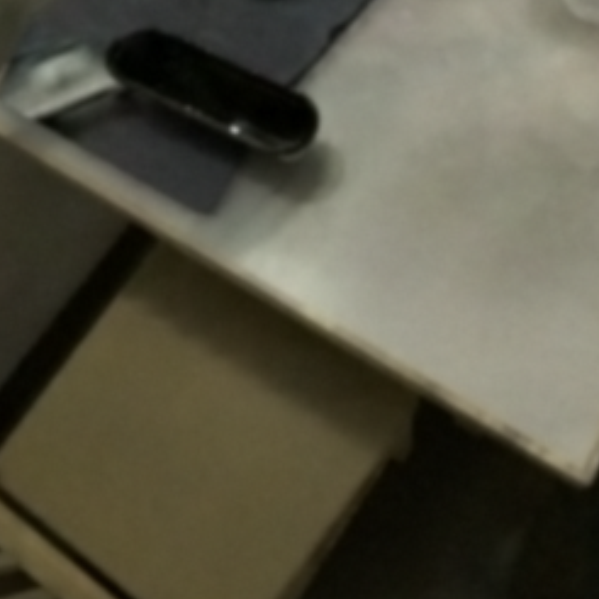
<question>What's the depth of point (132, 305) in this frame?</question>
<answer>roughly 1.110 m</answer>
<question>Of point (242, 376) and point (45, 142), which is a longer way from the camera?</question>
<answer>point (242, 376)</answer>
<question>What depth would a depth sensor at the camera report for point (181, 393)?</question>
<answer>roughly 1.062 m</answer>
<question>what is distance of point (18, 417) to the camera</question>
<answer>roughly 1.567 m</answer>
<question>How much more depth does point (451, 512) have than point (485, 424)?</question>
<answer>roughly 0.699 m</answer>
